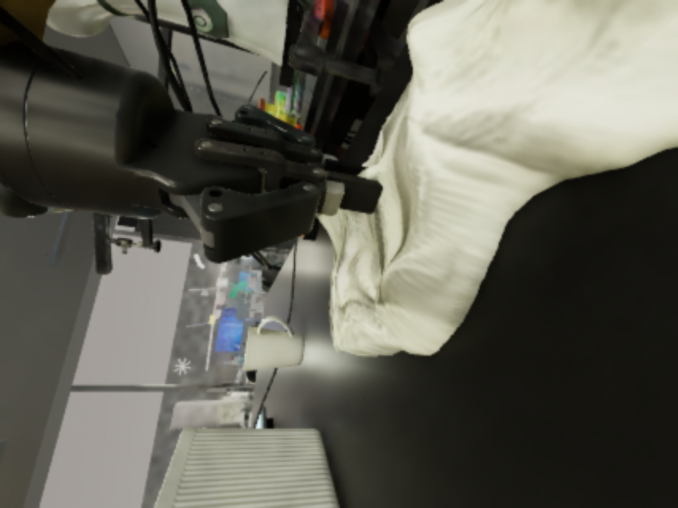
Measured from the camera, the point at 232,183 is 14.0cm away.
The difference in camera distance, the white mug at 261,343 minus the point at 431,126, is 39.5cm.
The range from the camera to the point at 308,111 is 45.1cm.
Looking through the camera, the point at 521,42 is about 9.4cm away.
Looking at the point at 550,40 and the point at 19,175, the camera sits closer to the point at 550,40.
The point at 640,75 appears at a camera distance of 7.3cm.
Going straight from the white mug at 261,343 to the point at 640,75 covers 54.6cm.
